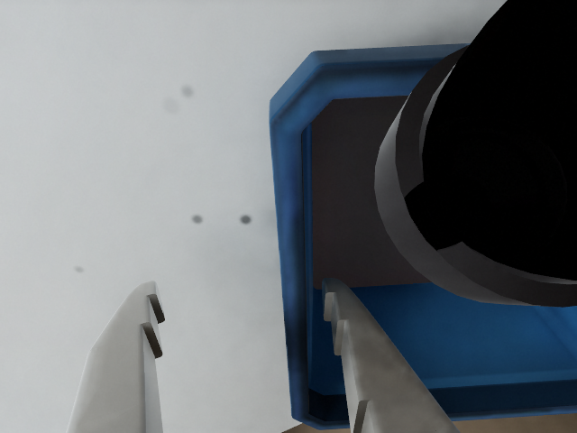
Input: State whether point (48, 189) appears left or right of the gripper.
Output: Left
Input: What lateral offset do the fingertips have to make up to be aligned with point (115, 128)?
Output: 1.9 inches to the left
Input: how much distance between gripper fingers and point (249, 105)
Output: ~2.2 inches
Input: Point (115, 128): how far in front of the fingers, along the direction the hand points?
Output: ~1.4 inches
Input: How far ahead along the tool axis is point (48, 189) from the TCP?
Output: ~1.3 inches
